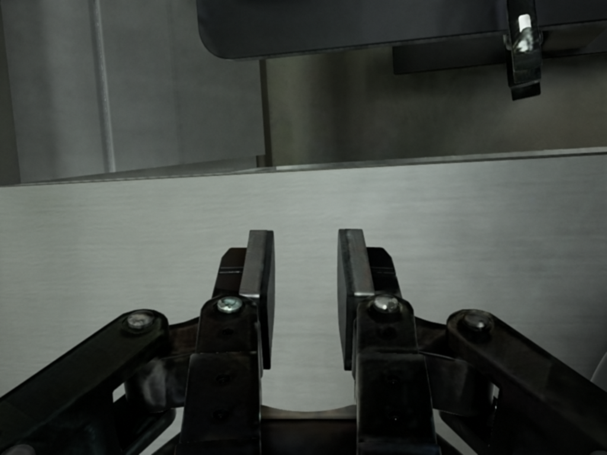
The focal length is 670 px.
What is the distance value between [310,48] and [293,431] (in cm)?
35.4

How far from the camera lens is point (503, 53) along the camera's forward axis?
119.7 cm

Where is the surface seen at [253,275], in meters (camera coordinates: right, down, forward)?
(-0.012, 0.011, 0.160)

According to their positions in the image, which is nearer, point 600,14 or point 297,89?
point 600,14

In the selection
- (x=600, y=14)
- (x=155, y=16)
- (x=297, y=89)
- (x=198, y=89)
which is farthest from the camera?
(x=297, y=89)

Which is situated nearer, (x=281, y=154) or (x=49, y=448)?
(x=49, y=448)

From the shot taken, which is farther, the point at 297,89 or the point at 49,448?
the point at 297,89

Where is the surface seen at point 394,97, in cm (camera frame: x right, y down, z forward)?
(18.4, -26.3, 136.0)

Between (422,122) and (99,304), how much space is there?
94.3 centimetres

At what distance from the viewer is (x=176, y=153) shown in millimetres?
948

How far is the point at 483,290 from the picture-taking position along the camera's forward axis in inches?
18.23

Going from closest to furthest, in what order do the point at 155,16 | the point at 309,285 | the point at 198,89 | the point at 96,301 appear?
the point at 309,285
the point at 96,301
the point at 155,16
the point at 198,89

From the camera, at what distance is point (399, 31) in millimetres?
417

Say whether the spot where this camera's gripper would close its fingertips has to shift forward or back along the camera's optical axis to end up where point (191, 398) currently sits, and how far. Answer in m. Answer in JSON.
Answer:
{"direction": "back", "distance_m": 0.078}

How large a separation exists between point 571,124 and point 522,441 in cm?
127.0

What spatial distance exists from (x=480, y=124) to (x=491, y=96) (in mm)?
56

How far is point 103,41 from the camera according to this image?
2.536 ft

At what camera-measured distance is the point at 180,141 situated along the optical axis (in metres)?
0.964

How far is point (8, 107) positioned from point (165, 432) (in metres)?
0.306

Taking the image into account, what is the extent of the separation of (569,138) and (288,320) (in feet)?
3.178

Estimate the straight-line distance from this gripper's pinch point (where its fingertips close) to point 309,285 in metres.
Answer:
0.308

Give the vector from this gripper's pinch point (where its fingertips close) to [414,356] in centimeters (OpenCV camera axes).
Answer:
(1.9, 1.4, -6.8)

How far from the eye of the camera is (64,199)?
540 millimetres

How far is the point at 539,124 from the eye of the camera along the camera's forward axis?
51.00 inches

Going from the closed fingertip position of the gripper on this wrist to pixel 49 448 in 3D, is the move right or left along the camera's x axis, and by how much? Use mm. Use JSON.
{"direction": "left", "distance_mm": 45}

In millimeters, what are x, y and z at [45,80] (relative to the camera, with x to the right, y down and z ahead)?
(-259, -148, 674)

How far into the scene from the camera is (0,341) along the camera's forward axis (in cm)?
57.6
